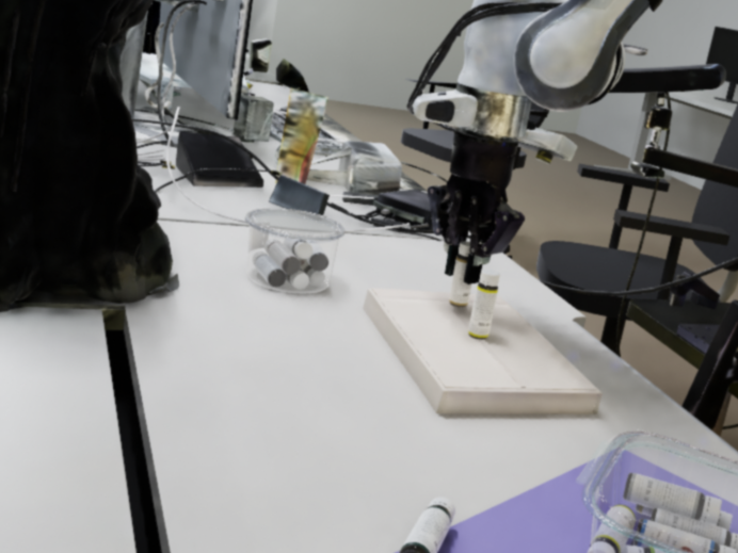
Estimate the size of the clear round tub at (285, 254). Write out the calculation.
Actual size ~ 10.5 cm
Edges: (247, 255), (332, 268)
Size in pixels = sqrt((332 - 247)**2 + (268 - 255)**2) = 86 px
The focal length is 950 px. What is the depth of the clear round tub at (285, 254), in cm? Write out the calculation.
Distance from the camera = focal length * actual size / size in pixels = 950 * 10.5 / 86 = 116.0 cm
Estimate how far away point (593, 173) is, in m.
2.730
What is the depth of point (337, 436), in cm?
84.6
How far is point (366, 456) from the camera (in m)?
0.821
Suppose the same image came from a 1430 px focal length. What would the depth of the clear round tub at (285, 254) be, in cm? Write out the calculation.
Distance from the camera = focal length * actual size / size in pixels = 1430 * 10.5 / 86 = 174.6 cm
